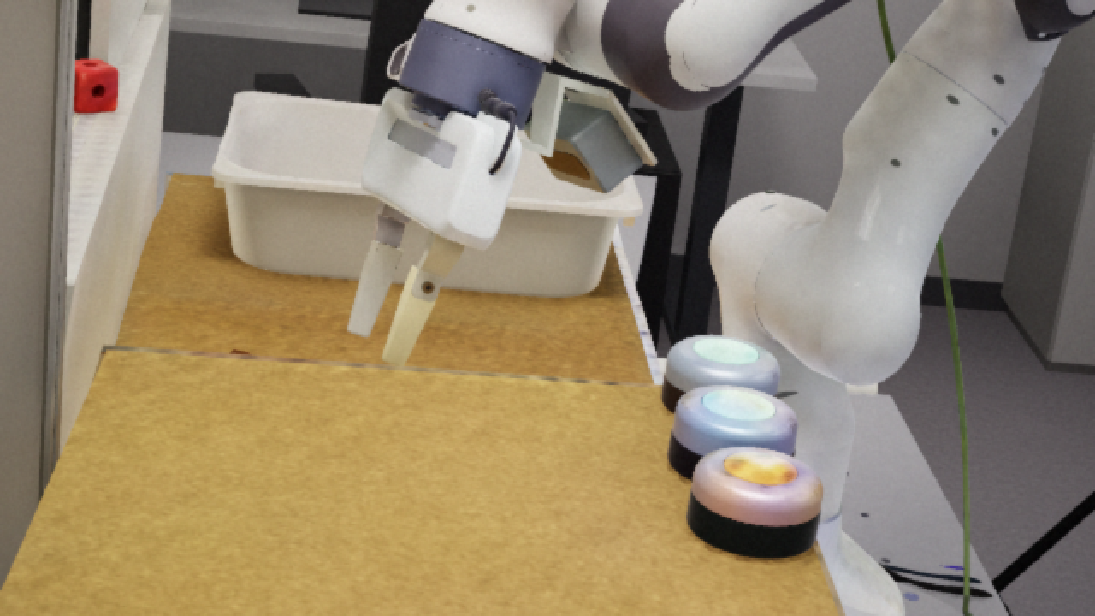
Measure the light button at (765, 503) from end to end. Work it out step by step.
Real size: about 7.2 cm
Endpoints: (689, 491), (820, 513)
Size in pixels = sqrt((820 - 689)^2 + (513 - 491)^2) = 133 px
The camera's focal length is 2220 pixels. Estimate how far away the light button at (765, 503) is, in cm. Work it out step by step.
Depth = focal length * real size / size in pixels = 2220 * 7.2 / 133 = 120.2 cm
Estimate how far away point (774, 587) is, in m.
1.166
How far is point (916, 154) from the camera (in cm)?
175.5
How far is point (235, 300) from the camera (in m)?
2.033
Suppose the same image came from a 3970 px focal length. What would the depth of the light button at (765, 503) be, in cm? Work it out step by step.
Depth = focal length * real size / size in pixels = 3970 * 7.2 / 133 = 214.9 cm
